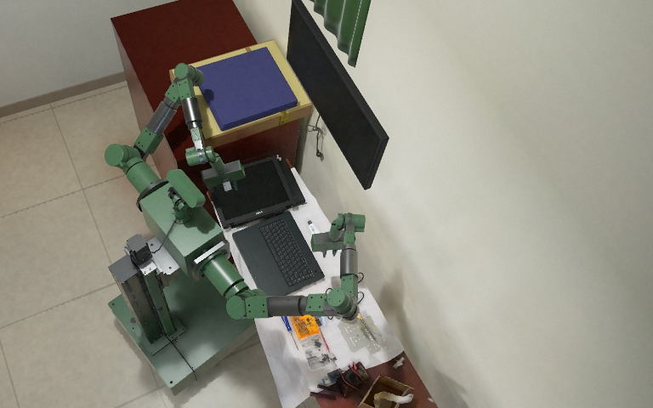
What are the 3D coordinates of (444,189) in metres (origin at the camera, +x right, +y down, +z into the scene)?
(0.364, -0.046, 1.882)

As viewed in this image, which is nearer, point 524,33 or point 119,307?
point 524,33

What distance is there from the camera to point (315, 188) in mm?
3049

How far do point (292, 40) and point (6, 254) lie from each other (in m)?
1.923

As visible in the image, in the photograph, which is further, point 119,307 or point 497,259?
point 119,307

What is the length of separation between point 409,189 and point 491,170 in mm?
510

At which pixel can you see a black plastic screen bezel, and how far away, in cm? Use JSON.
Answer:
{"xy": [235, 221], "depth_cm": 253.9}

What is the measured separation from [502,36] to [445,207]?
662 mm

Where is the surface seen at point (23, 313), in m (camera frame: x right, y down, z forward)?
(-1.511, 0.545, 3.033)

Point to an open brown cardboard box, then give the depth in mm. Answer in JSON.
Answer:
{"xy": [397, 391], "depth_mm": 2330}

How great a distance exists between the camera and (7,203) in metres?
3.294

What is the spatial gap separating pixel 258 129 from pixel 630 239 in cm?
167.9

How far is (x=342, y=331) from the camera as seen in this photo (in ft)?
7.928

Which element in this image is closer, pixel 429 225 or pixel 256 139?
pixel 429 225

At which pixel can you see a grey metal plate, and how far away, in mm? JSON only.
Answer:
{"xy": [346, 334], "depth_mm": 2412}

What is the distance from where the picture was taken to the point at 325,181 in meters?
2.871

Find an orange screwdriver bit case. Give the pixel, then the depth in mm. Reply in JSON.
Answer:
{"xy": [303, 333], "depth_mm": 2387}

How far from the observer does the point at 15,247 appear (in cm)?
318.5

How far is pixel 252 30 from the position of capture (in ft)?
9.983

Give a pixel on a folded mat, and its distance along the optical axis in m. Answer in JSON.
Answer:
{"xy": [246, 93], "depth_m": 2.558}

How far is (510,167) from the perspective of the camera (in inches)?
60.61

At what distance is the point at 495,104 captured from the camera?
1.502 meters
